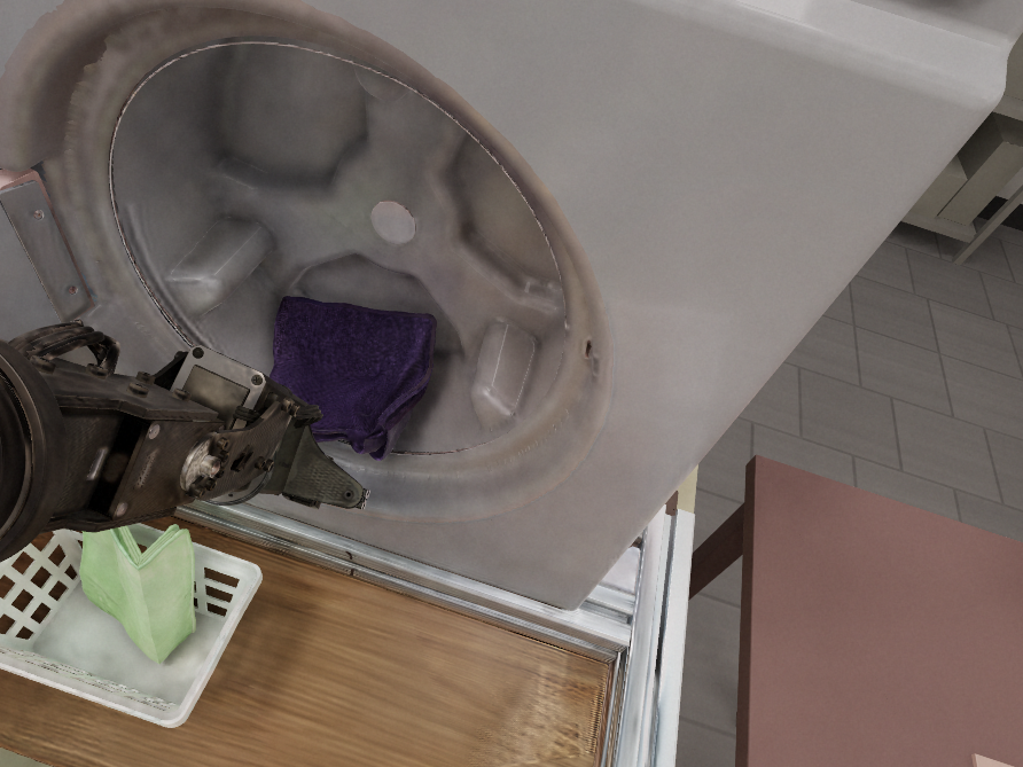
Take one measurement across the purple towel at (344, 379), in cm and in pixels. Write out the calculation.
Physical size ≈ 9.7 cm
Endpoints: (271, 370), (425, 389)
Size in pixels = √((425 − 271)² + (389 − 370)²) = 155 px
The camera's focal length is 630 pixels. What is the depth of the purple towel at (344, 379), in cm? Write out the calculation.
Depth = focal length × physical size / size in pixels = 630 × 9.7 / 155 = 39.4 cm
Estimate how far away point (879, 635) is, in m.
0.660
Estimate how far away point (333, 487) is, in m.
0.298
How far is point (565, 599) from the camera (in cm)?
42.0
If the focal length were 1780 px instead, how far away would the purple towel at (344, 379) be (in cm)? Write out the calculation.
Depth = focal length × physical size / size in pixels = 1780 × 9.7 / 155 = 111.4 cm
